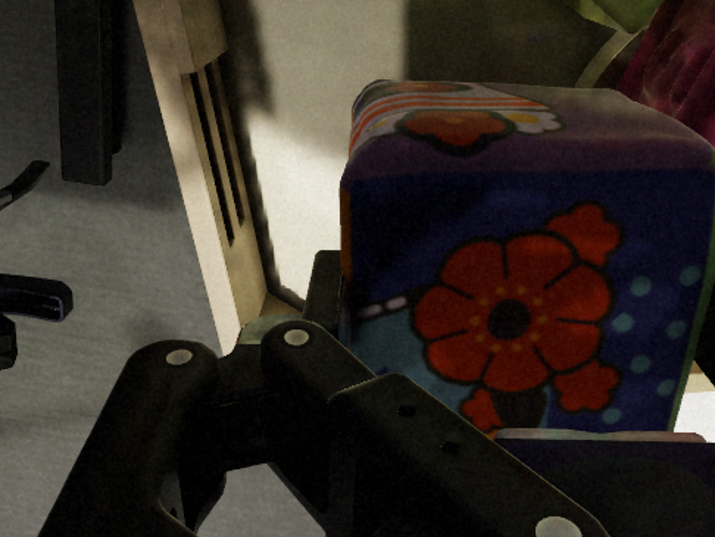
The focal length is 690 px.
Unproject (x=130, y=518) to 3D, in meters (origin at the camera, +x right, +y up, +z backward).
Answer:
(-0.026, -0.029, -0.079)

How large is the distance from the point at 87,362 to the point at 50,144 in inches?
15.15

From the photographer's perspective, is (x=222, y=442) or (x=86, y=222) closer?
(x=222, y=442)

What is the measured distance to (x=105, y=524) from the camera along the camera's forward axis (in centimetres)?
7.8

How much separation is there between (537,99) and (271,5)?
11.9 centimetres

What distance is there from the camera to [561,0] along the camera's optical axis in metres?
0.236

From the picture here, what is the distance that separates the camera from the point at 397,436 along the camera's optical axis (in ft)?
0.284

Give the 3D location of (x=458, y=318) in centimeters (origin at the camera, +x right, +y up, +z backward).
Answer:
(2.1, -1.0, -14.4)

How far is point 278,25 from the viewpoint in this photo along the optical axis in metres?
0.243

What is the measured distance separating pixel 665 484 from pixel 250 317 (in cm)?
18.5

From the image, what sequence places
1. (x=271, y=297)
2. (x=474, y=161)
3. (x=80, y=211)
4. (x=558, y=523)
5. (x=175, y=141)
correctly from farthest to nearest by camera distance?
(x=80, y=211)
(x=271, y=297)
(x=175, y=141)
(x=474, y=161)
(x=558, y=523)

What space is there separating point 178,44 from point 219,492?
0.439ft

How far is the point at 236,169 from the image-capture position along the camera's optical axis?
0.844 feet

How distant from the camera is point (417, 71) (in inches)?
9.75

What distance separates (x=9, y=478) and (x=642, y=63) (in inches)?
55.62

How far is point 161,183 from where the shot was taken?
1.045 m

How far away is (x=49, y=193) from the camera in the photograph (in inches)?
41.75

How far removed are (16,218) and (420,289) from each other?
1.091 m

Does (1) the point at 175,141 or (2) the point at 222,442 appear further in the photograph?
(1) the point at 175,141

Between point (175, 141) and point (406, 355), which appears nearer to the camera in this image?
point (406, 355)

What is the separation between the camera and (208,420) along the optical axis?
0.356 ft

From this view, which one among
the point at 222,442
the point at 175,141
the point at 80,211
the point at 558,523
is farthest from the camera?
the point at 80,211

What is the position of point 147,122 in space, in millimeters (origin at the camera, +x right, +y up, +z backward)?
(-305, 212, -1006)
